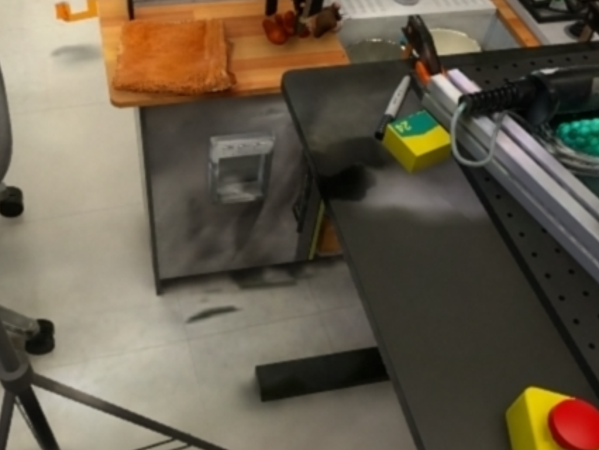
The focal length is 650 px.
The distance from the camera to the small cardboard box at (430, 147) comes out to 28.2 inches.
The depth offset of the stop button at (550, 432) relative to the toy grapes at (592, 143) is -8.7 inches.
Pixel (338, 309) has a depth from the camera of 57.5 inches.
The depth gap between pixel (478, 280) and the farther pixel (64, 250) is 32.3 inches.
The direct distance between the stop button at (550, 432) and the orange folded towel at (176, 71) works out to 28.9 inches.
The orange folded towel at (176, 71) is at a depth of 39.3 inches.
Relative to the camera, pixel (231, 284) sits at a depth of 57.7 inches.
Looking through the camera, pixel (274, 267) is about 59.5 inches away.
